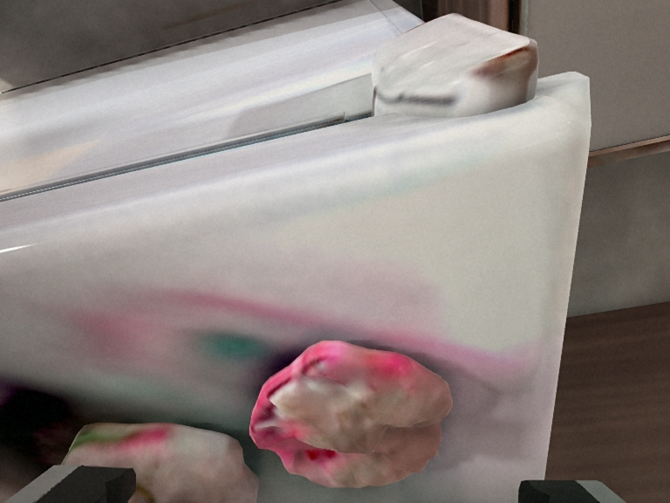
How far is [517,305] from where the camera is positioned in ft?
0.35

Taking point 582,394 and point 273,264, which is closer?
point 273,264

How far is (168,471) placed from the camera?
122mm

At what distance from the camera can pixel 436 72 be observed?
9.3 cm

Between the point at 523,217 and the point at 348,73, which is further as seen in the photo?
the point at 348,73

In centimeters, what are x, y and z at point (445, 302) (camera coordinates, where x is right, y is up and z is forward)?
(2.9, -1.4, 10.6)

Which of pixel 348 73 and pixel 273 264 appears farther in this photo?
pixel 348 73

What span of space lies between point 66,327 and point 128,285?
2.5 centimetres

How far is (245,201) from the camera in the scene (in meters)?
0.09

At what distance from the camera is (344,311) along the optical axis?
0.351ft

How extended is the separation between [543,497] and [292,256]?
0.07m

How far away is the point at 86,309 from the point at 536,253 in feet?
0.38

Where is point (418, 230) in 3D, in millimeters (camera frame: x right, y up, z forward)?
(19, 5, 93)

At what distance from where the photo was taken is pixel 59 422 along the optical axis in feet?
0.44

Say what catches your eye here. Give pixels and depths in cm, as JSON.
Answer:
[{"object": "white hinge cover", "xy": [403, 69], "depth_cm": 11.5}]

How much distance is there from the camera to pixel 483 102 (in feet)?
0.28

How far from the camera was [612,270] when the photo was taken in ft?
3.08

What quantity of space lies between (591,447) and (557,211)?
90.9 centimetres
